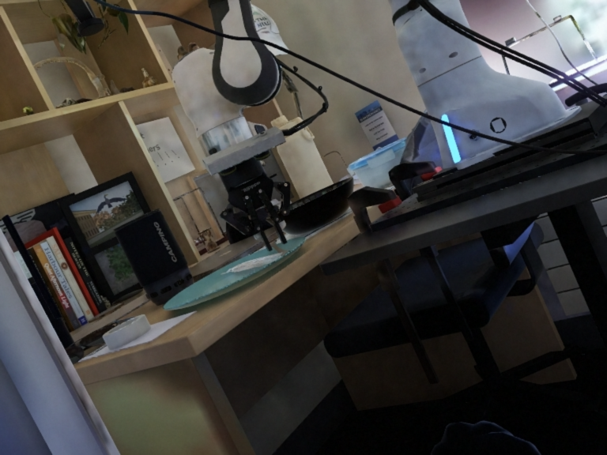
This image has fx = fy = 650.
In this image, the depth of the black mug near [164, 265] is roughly 1.29 m.
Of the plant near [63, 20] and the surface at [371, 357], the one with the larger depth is the surface at [371, 357].
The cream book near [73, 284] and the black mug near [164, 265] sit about 0.30 m from each other.
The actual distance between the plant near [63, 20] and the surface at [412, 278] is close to 1.09 m.
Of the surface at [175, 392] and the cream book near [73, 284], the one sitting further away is the cream book near [73, 284].
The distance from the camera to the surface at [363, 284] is 2.15 m.
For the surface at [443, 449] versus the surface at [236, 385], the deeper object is the surface at [236, 385].
